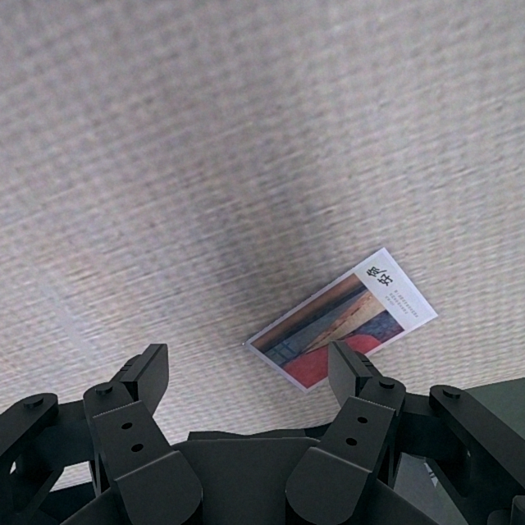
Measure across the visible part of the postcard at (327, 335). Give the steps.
Real span: about 13.9 cm
Endpoints: (276, 370), (410, 281)
Apparent span = sqrt((410 - 276)^2 + (370 - 281)^2) = 161 px
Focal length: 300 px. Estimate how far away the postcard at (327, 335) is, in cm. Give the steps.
Distance from the camera = focal length * real span / apparent span = 300 * 13.9 / 161 = 25.9 cm
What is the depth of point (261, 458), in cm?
7.1
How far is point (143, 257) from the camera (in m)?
0.217
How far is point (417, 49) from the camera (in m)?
0.162
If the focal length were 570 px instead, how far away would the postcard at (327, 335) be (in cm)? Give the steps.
Distance from the camera = focal length * real span / apparent span = 570 * 13.9 / 161 = 49.2 cm
